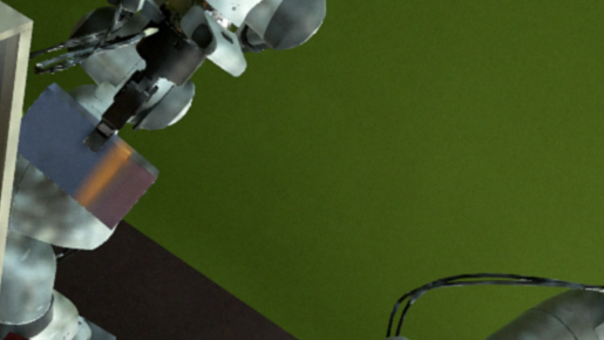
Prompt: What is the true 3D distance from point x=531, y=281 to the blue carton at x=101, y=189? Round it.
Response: 0.5 m

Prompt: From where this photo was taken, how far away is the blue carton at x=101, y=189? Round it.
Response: 1.3 m

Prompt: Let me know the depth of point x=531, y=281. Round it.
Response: 1.3 m

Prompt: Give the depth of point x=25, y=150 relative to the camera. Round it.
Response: 1.3 m

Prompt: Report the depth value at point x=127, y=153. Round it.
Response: 1.3 m

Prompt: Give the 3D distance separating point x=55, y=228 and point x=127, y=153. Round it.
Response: 0.2 m

